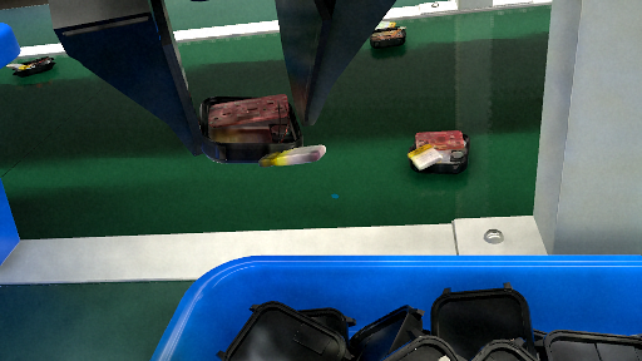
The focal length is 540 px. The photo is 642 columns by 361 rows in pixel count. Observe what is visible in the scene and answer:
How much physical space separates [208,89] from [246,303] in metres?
0.330

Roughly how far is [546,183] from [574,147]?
0.038m

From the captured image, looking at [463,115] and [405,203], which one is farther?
[463,115]

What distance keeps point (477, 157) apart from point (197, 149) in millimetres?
219

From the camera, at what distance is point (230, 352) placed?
21.1cm

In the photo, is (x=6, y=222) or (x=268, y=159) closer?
(x=268, y=159)

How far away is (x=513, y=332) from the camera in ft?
0.653

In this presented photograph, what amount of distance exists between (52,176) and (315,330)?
0.294 metres

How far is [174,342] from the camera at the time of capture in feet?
0.685

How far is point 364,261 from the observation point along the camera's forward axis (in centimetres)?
23.4

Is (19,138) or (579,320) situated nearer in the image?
(579,320)

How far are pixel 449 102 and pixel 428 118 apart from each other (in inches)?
1.27

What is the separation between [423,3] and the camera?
68.1cm

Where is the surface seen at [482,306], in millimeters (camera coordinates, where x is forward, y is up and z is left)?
(210, -49, -63)

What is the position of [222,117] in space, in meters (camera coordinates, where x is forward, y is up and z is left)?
(0.208, 0.024, 0.038)

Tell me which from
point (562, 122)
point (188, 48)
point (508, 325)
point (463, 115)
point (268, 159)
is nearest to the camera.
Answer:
point (268, 159)

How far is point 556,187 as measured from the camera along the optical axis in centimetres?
23.9

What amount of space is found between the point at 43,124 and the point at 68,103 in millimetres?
48

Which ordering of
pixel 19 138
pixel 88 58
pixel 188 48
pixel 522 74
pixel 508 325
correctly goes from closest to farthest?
pixel 88 58 < pixel 508 325 < pixel 522 74 < pixel 19 138 < pixel 188 48

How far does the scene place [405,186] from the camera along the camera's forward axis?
0.339 meters

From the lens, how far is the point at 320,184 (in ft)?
1.160

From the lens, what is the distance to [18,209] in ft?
1.245

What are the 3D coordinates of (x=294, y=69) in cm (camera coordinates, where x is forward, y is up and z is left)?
(19.5, 4.0, 1.0)
